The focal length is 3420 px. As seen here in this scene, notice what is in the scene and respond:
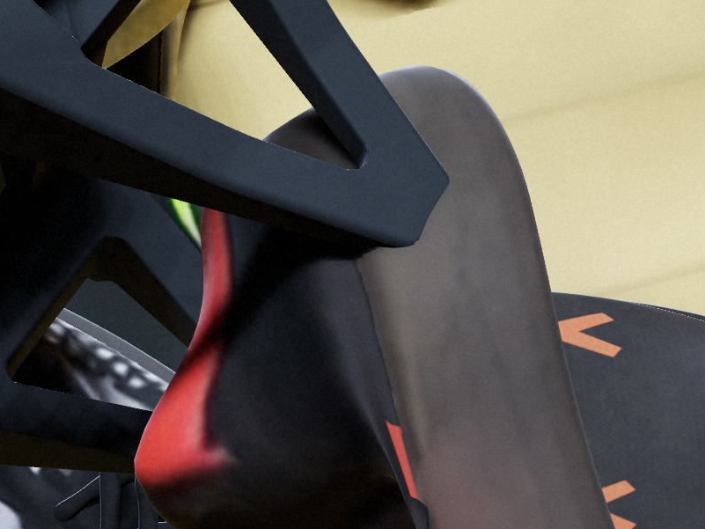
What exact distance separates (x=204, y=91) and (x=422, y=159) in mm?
421

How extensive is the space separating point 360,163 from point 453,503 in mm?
60

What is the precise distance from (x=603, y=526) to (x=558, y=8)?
473 mm

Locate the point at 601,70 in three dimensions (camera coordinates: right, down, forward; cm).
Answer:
(7.0, -5.4, 95.6)

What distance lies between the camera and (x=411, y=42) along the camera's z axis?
96.0cm

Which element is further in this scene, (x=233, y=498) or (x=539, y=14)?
(x=539, y=14)

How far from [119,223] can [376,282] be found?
10.9 cm

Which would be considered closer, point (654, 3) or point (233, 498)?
point (233, 498)

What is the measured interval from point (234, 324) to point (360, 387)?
1.40 inches

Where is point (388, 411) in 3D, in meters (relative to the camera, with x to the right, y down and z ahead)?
(0.005, 0.022, 0.516)

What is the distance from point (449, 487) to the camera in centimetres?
50.9

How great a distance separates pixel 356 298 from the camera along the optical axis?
526 mm

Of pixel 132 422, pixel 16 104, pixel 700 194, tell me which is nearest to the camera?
pixel 16 104

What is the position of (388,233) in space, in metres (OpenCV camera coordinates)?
(0.006, -0.005, 0.526)

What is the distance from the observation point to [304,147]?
54.7 centimetres

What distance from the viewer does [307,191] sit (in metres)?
0.524

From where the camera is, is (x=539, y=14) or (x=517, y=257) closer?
(x=517, y=257)

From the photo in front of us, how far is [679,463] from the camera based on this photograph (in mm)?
853

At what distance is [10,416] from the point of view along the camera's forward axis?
599mm

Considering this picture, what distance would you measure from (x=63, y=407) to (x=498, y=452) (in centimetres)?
11.6

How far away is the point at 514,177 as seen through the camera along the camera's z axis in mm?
536

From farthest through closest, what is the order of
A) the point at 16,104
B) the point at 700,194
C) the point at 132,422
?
1. the point at 700,194
2. the point at 132,422
3. the point at 16,104

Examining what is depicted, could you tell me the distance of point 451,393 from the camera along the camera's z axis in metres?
0.515
